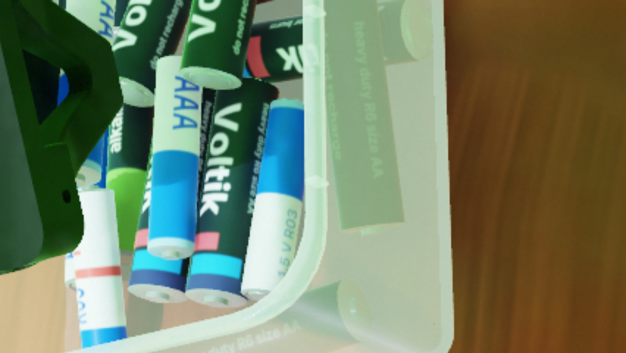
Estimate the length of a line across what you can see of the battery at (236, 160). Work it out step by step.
Real size: about 5.2 cm
Edge pixels: (215, 307), (249, 76)
Size in pixels = sqrt((249 - 215)^2 + (307 - 76)^2) = 233 px
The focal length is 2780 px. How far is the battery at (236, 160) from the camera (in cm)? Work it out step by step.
Depth = focal length * real size / size in pixels = 2780 * 5.2 / 233 = 62.0 cm
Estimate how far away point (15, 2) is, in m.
0.528
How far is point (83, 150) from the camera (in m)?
0.553
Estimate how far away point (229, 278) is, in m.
0.603
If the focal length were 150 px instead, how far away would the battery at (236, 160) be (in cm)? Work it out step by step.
Depth = focal length * real size / size in pixels = 150 * 5.2 / 233 = 3.3 cm
